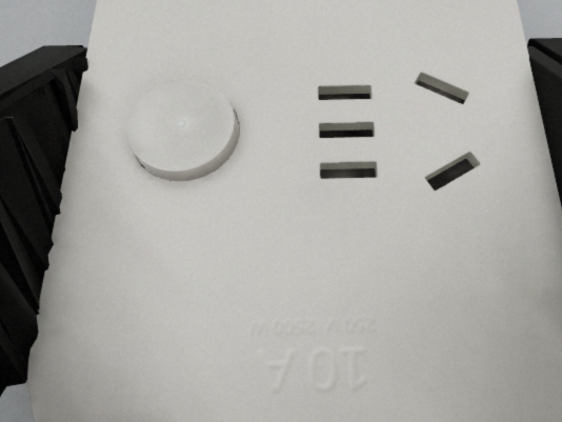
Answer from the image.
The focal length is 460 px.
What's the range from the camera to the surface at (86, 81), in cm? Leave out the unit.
7.2
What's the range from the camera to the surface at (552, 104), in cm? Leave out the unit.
6.0
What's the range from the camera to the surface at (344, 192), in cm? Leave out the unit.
6.2
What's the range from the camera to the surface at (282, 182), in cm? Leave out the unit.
6.3
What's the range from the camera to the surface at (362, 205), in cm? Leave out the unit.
6.1
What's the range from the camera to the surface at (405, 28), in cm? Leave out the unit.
7.1
